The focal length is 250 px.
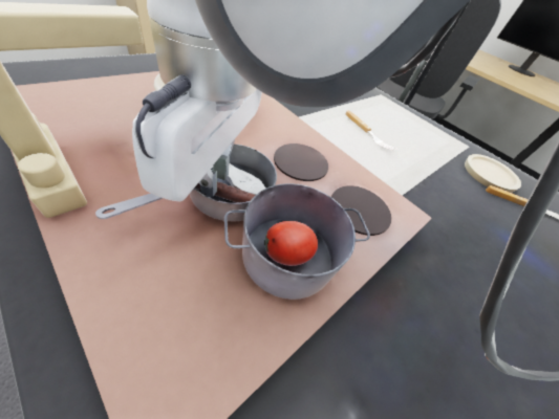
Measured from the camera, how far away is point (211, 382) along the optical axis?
0.217 metres

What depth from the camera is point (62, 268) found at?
0.843 ft

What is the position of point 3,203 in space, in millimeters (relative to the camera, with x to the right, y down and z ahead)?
(-365, -8, 337)

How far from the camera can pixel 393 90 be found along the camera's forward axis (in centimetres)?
183.8

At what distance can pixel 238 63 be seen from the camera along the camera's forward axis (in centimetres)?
10.8

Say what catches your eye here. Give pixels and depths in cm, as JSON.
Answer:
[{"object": "grey deep pot", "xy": [276, 204], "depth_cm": 31.6}, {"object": "red tomato", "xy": [279, 243], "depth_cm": 26.5}, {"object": "fork", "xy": [380, 142], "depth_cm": 61.1}, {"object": "beige round plate", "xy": [482, 163], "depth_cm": 63.1}, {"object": "knife", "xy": [520, 201], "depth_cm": 54.8}]

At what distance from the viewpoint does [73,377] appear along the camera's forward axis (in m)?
0.236

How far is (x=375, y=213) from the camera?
1.269ft

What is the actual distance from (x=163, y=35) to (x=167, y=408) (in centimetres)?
28.6

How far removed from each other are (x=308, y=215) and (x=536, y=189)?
246 millimetres

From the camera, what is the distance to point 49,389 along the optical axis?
22.8 cm

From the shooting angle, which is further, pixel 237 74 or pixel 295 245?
pixel 295 245

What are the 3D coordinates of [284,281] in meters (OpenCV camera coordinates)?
(0.005, 0.068, 0.235)

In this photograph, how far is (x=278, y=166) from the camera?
41.8 cm

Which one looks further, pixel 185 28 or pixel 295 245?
pixel 295 245

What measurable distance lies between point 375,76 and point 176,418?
0.270m

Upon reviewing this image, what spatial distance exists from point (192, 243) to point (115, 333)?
0.365 feet

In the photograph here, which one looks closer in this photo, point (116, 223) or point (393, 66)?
point (393, 66)
